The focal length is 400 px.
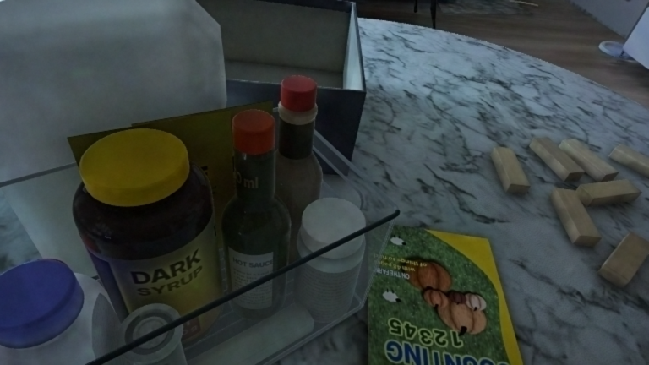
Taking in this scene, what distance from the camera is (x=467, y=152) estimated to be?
1.807 feet

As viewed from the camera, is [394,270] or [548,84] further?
[548,84]

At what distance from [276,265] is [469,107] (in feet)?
1.559

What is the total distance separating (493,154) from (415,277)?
252mm

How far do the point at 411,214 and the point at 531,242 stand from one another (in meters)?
0.132

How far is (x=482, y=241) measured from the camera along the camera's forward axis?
424mm

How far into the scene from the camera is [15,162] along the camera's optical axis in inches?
9.92

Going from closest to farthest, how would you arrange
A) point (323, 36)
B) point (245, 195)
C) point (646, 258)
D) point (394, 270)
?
point (245, 195), point (394, 270), point (646, 258), point (323, 36)

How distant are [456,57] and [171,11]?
64.3 centimetres

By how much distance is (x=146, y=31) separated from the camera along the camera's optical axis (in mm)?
255

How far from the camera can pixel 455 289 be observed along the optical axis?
0.373 metres

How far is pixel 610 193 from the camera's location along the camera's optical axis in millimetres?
491

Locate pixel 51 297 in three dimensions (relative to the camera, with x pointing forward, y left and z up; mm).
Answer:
(184, 124, -53)

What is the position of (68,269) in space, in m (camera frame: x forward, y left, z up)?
(0.196, 0.125, -0.042)

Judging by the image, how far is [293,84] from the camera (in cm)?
26.8

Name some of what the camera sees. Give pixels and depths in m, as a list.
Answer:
- green sauce bottle (247, 218): 0.261 m

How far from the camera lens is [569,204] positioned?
0.469 meters

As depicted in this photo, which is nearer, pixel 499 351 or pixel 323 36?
pixel 499 351
